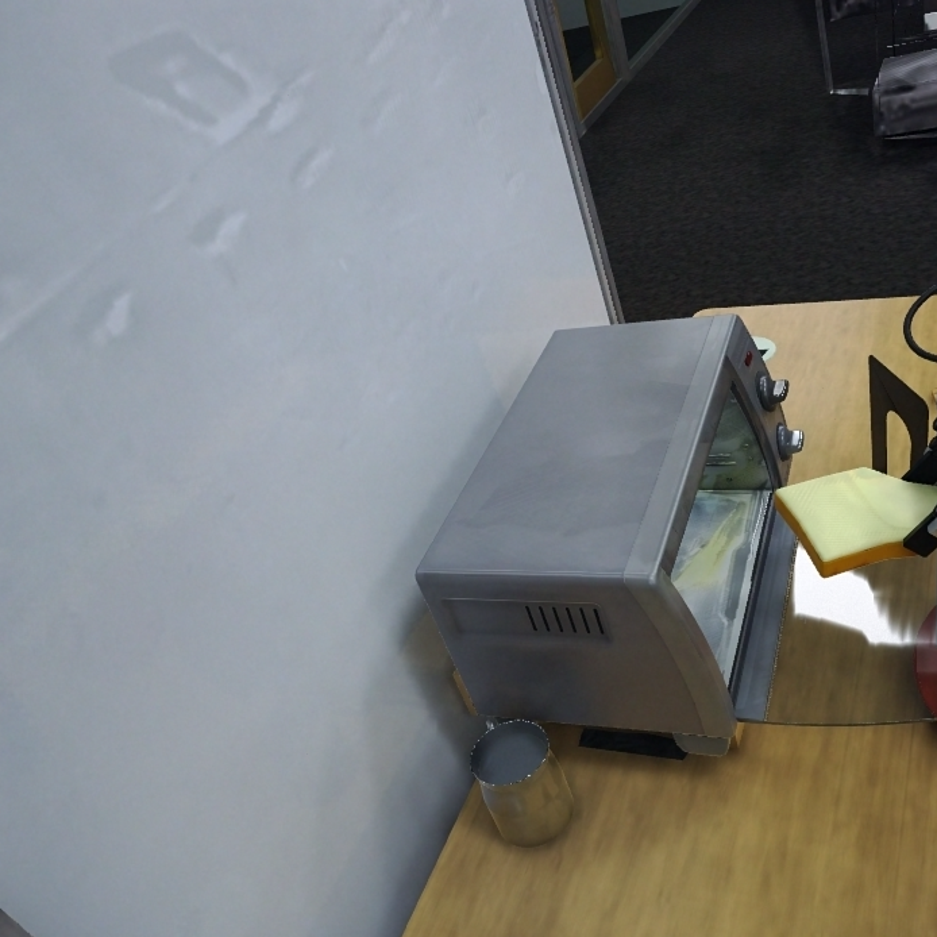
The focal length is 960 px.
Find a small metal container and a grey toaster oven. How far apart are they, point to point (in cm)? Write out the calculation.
Small metal container: at (515, 794), depth ≈ 77.8 cm
Grey toaster oven: at (592, 555), depth ≈ 71.3 cm
Offset across the image ≈ 20.5 cm
Depth offset = 77.8 − 71.3 = 6.5 cm
Distance = √(offset across the image² + depth offset²) = √(20.5² + 6.5²) = 21.5 cm
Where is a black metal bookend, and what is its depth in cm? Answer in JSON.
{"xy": [914, 409], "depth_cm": 92.7}
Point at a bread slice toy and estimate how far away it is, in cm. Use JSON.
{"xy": [858, 523], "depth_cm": 75.8}
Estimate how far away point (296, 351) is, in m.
0.730
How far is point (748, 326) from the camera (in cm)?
142.0
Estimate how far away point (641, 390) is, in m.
0.875
